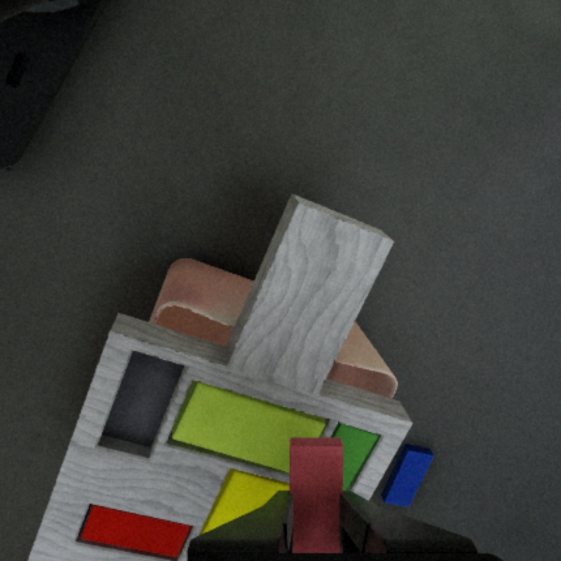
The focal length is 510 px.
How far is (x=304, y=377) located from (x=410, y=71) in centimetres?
16.0

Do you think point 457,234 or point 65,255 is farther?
point 457,234

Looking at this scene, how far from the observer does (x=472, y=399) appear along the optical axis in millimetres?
328

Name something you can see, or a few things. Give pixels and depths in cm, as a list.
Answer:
- small blue block (409, 484): 33.6 cm
- slotted board (124, 454): 21.0 cm
- small red block (108, 527): 22.3 cm

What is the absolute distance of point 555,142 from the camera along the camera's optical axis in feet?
0.901

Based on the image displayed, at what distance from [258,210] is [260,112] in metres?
0.049

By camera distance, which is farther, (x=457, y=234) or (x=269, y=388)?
(x=457, y=234)

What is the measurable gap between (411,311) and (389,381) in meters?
0.071

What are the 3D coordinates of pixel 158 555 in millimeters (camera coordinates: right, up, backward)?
(-55, -123, -233)

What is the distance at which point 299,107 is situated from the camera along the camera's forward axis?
25.2cm

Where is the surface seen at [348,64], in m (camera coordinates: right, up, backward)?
(0.034, 0.106, -0.248)

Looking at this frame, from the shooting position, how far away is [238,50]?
0.240 meters

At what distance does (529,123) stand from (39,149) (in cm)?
24.9

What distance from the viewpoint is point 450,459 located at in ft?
1.127

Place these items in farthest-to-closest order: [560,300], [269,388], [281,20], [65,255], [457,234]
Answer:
[560,300] > [457,234] > [65,255] > [281,20] > [269,388]

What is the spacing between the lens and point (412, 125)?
262 millimetres

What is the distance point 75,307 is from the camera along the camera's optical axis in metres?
0.274

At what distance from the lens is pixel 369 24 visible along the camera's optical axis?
0.795 feet
